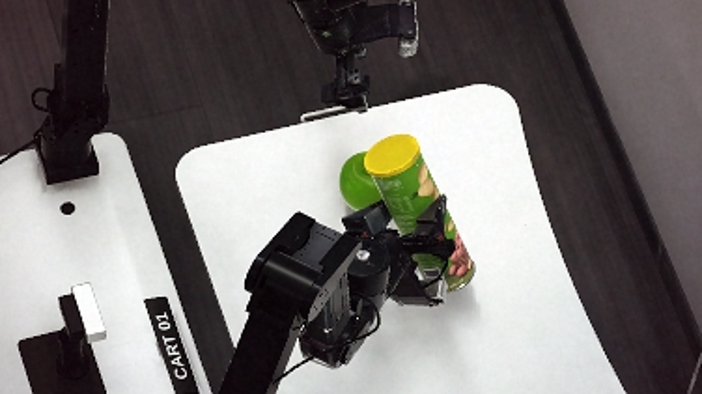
**Question:** For point <506, 197> and point <10, 135>, whose distance to the camera is larger?
**Answer:** point <10, 135>

**Question:** Which is closer to the camera if you compare point <148, 116> and point <183, 355>?
**Answer:** point <183, 355>

**Question:** Compute the depth of point <669, 316> in camera coordinates. In meters, please. No need to be exact. Digits only.
**Answer:** 4.9

**Question:** What distance separates point <148, 116> from point <631, 36>? In meters, please. No need to be exact. Digits only.
**Answer:** 0.8

**Question:** Checking: how far is point <525, 73> from my camera right now? In meters, please. No need to be exact. Digits only.
**Answer:** 5.1

**Question:** I'd like the distance from the camera to point <631, 36>. In meters, please. No need to be exact. Digits only.
**Answer:** 4.8

